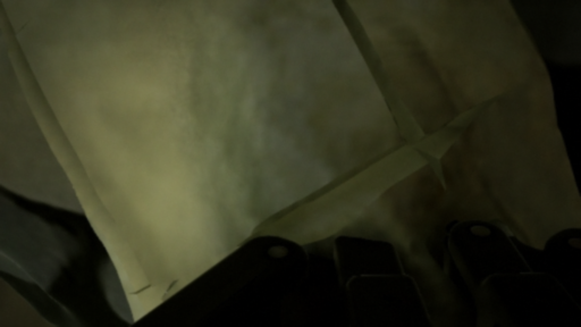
Query: What is the depth value of the surface at 471,258?
Result: ~118 mm
Query: Figure out whether the surface at 274,239 or the surface at 536,154 is nearer the camera.
Result: the surface at 274,239
Query: Along the viewing direction, how far away is the surface at 278,109?
Result: ~133 mm
Query: Report the depth value at the surface at 445,35.
Result: ~140 mm
Query: Depth to the surface at 32,97, please.
Result: ~183 mm
